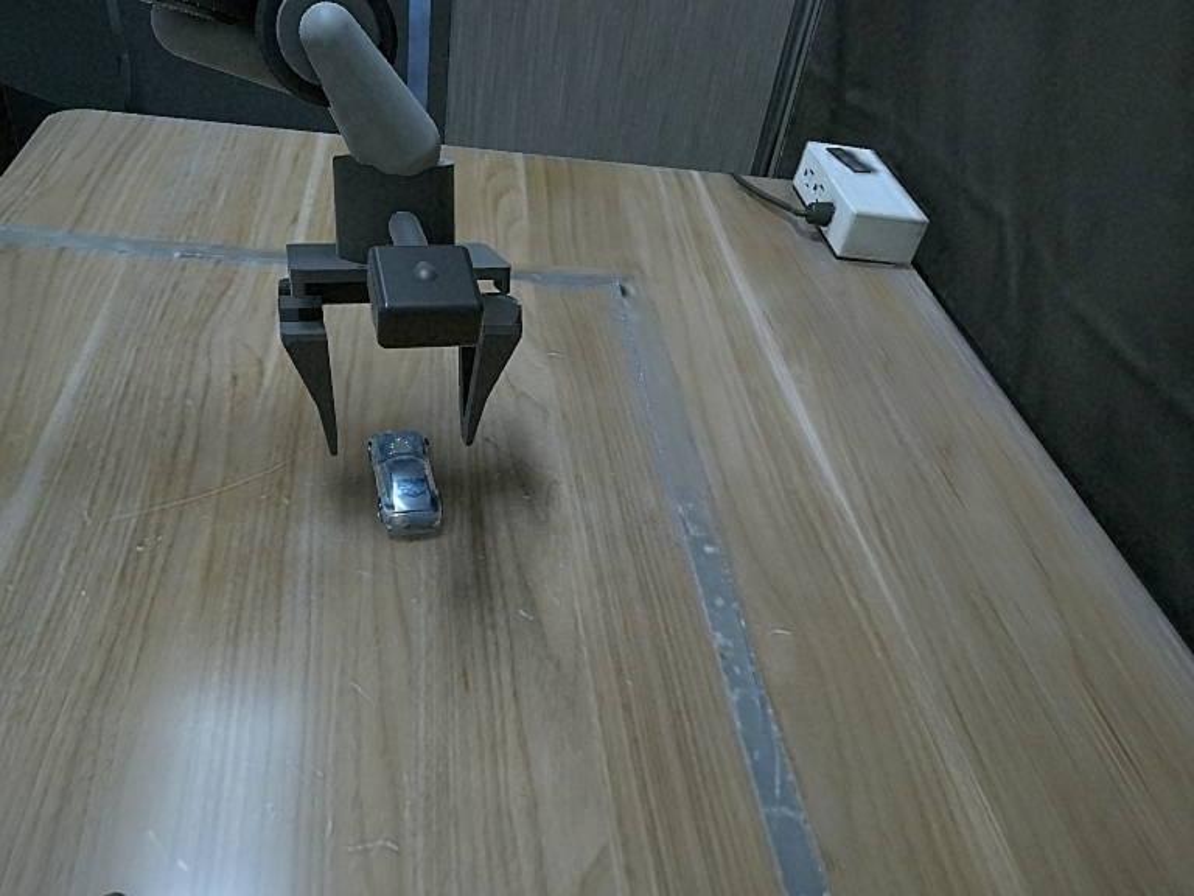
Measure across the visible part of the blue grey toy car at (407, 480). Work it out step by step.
Actual size ≈ 2.9 cm
Endpoints: (377, 486), (431, 477)
Apparent size = √((431 - 377)² + (486 - 477)²) = 55 px
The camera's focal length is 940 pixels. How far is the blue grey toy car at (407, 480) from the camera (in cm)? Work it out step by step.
Distance = focal length · actual size / apparent size = 940 · 2.9 / 55 = 49.6 cm
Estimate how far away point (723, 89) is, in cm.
209.7
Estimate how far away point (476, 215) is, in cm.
76.8
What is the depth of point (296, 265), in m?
0.425
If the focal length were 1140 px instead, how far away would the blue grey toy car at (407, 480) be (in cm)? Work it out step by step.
Distance = focal length · actual size / apparent size = 1140 · 2.9 / 55 = 60.1 cm
